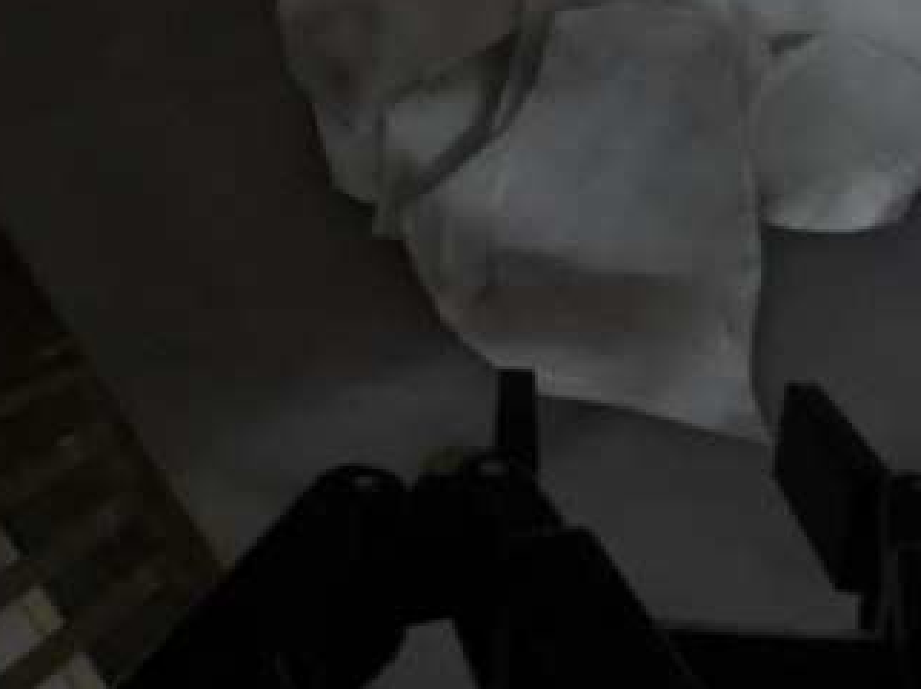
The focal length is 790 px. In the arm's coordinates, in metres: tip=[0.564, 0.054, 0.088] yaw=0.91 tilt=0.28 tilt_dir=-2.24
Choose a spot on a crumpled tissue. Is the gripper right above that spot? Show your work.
Crumpled tissue: pixel (650, 250)
Where the gripper would land: (686, 308)
Offset right in the image ≈ -0.011 m
Offset up in the image ≈ 0.019 m
Image right, in the arm's axes = (cos(yaw), sin(yaw)) = (cos(0.91), sin(0.91)) = (0.614, 0.790)
Image up, in the arm's axes = (-sin(yaw), cos(yaw)) = (-0.790, 0.614)
Move = offset right * image right + offset up * image up = -0.011 * (0.614, 0.790) + 0.019 * (-0.790, 0.614) = (-0.022, 0.003) m
New position = tip + move = (0.564, 0.054) + (-0.022, 0.003) = (0.542, 0.057) m
Distance to move = sqrt((-0.022)^2 + 0.003^2) = 0.022 m
Lined up (within 0.02 m)? 0.022 >= 0.02, so no
